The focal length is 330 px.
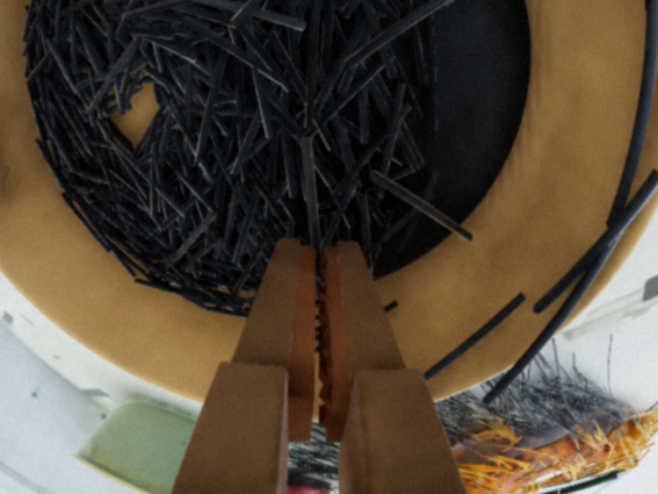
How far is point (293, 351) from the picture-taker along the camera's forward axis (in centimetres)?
3.9

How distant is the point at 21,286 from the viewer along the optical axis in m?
0.065

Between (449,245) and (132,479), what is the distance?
250mm

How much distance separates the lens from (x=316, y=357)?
0.085m

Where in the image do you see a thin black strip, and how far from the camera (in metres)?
(262, 12), 0.047 metres

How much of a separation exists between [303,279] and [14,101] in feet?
0.326

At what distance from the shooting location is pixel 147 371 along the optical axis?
0.081 metres

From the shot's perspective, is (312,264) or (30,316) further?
(30,316)

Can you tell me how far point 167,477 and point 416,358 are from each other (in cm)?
22.2

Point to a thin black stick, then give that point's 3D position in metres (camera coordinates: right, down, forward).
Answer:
[173,202], at (-0.041, -0.012, 0.080)

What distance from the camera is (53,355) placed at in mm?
240

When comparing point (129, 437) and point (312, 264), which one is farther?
point (129, 437)

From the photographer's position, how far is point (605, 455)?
0.170 metres

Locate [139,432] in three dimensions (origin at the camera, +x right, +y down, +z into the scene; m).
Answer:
(-0.147, 0.146, 0.202)

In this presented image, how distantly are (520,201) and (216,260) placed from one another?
3.10 inches

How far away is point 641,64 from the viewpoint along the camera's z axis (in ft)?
0.075

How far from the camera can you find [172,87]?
2.54 inches

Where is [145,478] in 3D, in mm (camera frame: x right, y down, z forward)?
(-128, 164, 170)
